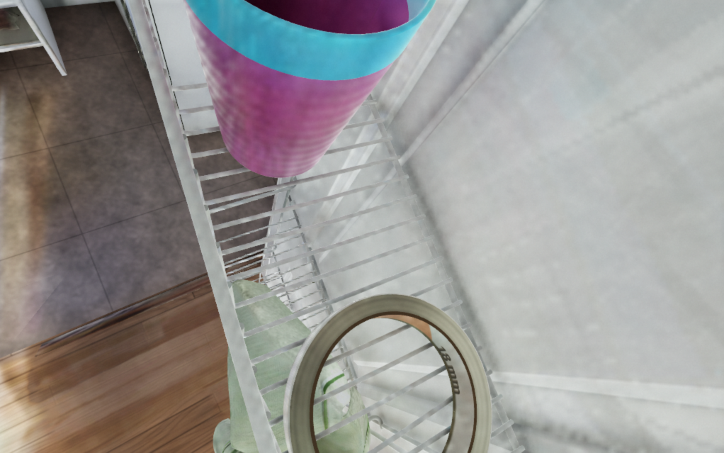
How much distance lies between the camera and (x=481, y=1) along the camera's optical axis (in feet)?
0.497

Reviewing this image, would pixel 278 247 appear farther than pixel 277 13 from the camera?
Yes

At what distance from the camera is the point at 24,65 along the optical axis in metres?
1.179

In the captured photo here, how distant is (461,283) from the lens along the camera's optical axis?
0.682ft

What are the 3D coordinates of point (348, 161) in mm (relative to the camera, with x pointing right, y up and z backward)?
(-12, 55, -305)

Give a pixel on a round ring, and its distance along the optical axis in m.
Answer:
(461, 368), 0.171 m

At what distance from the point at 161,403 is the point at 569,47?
48.98 inches

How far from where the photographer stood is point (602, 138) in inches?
4.61

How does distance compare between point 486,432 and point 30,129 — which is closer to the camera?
point 486,432

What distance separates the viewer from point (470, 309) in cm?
20.6

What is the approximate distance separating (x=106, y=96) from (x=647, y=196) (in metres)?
1.547

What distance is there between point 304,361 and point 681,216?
0.137 metres

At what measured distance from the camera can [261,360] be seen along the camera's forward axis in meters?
0.159

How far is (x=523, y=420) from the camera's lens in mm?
200

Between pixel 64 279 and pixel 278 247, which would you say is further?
pixel 64 279

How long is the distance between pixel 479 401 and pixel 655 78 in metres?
0.141

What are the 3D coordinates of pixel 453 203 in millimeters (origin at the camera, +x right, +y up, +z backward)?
(50, 13, -195)

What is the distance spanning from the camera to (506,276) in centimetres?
17.3
